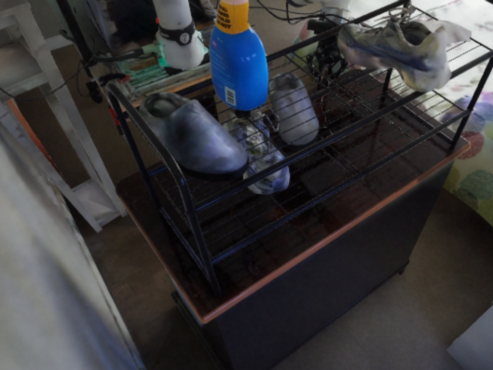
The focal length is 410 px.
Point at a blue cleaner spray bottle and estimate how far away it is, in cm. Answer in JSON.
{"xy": [235, 47], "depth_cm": 70.4}
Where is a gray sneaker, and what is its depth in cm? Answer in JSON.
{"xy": [417, 53], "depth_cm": 78.3}
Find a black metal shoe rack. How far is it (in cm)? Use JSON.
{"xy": [190, 208], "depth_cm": 64.2}
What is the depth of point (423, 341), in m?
1.651
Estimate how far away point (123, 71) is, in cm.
145.3
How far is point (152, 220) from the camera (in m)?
1.031
